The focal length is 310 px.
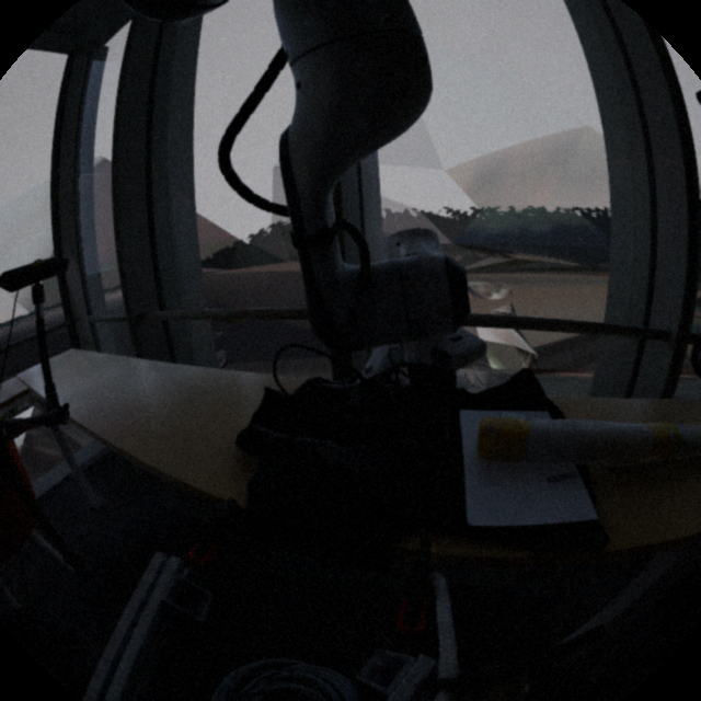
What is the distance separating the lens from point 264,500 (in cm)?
37.8

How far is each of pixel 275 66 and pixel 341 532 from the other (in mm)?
501

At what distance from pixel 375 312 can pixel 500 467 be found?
1.088ft

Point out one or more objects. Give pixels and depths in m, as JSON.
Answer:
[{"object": "grey cable coil", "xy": [332, 677], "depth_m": 0.156}, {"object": "white rectangular slab", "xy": [570, 506], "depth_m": 0.313}]

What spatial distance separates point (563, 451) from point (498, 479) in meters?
0.114

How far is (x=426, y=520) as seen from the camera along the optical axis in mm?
353

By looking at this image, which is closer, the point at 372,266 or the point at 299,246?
the point at 299,246

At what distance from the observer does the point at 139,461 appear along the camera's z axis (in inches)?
19.67

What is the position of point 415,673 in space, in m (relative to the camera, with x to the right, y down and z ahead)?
(0.053, 0.263, 0.144)

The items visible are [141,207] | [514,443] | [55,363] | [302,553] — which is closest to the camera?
[302,553]

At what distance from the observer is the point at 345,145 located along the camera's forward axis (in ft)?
0.623

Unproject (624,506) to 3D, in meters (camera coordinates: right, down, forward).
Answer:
(0.430, 0.244, 0.294)

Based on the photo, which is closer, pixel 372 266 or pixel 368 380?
pixel 372 266

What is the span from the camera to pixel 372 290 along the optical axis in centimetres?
29.8

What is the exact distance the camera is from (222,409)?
2.288 feet

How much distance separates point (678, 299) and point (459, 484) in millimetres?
814

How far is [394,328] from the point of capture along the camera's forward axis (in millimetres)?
306

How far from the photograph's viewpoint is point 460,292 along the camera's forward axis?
286 mm
